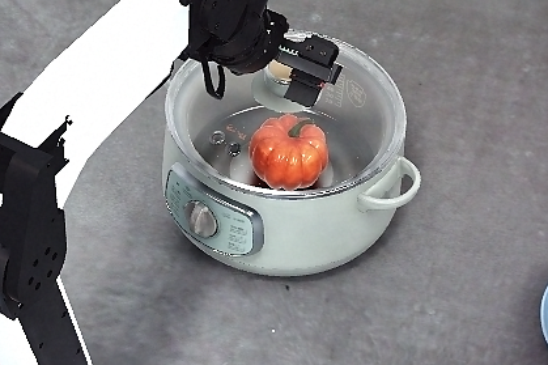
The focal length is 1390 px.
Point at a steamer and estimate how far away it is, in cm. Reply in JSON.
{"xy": [242, 245], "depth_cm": 134.9}
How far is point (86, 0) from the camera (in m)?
1.701
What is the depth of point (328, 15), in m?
1.683
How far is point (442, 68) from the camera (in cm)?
162.1
